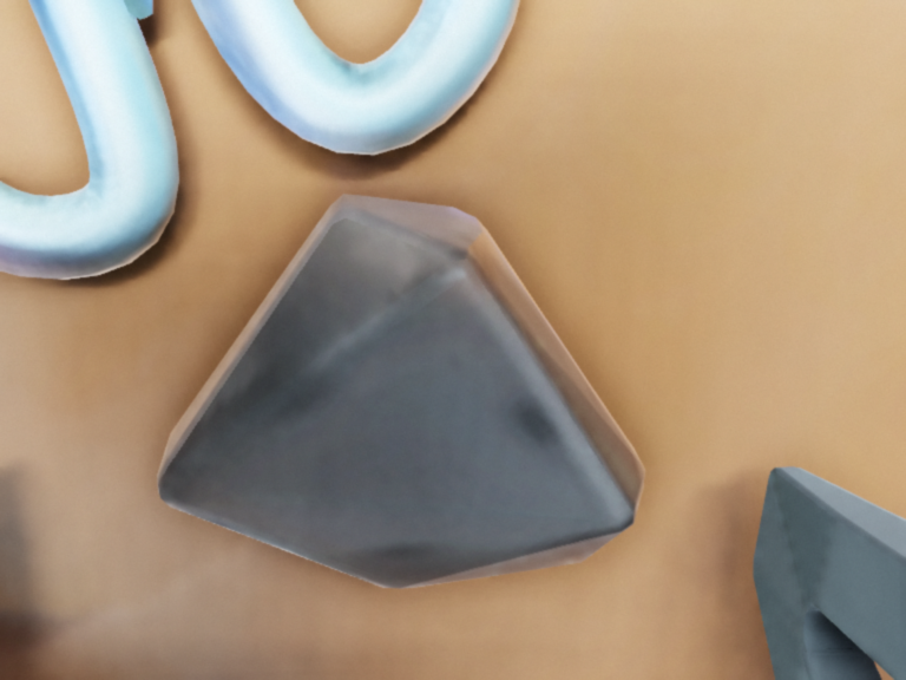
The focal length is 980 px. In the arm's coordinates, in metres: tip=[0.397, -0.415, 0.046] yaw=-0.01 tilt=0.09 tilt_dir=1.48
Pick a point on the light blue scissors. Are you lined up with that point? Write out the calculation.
Light blue scissors: pixel (35, 242)
Going straight down, the gripper lands at: (370, 444)
Error right in the picture ~ -0.032 m
Error up in the picture ~ 0.029 m
Picture right, in the arm's axes = (cos(yaw), sin(yaw)) = (cos(-0.01), sin(-0.01)) = (1.000, -0.010)
Picture up, in the arm's axes = (-sin(yaw), cos(yaw)) = (0.010, 1.000)
Move = error right * picture right + error up * picture up = -0.032 * (1.000, -0.010) + 0.029 * (0.010, 1.000) = (-0.032, 0.029) m
Goal = tip + move = (0.397, -0.415) + (-0.032, 0.029) = (0.365, -0.386) m
Distance to move = sqrt((-0.032)**2 + 0.029**2) = 0.043 m
Lined up (within 0.02 m)? 0.043 >= 0.02, so no
